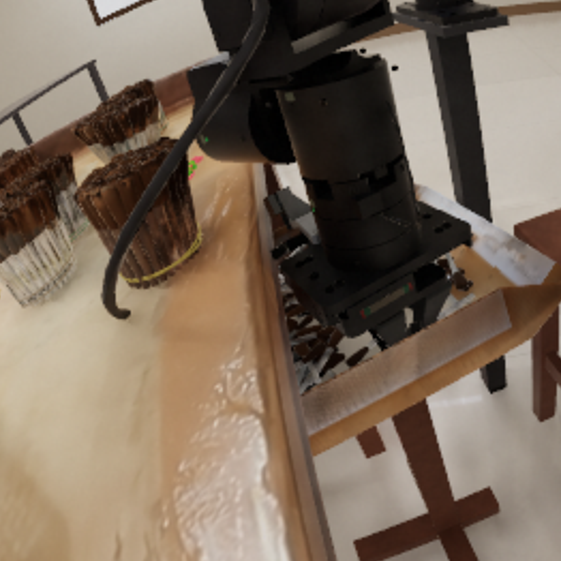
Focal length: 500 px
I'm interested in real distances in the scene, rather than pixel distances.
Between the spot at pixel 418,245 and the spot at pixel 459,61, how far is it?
Straight line: 425 mm.
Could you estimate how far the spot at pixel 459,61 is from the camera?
About 570 mm from the camera.
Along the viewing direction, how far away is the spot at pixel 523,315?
292 mm from the camera.
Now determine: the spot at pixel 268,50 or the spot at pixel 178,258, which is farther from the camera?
The spot at pixel 178,258 is deeper.
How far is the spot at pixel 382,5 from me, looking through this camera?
Looks like 224 mm.
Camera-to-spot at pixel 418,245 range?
Estimated at 271 mm.
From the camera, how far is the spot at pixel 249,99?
That's 257 mm.
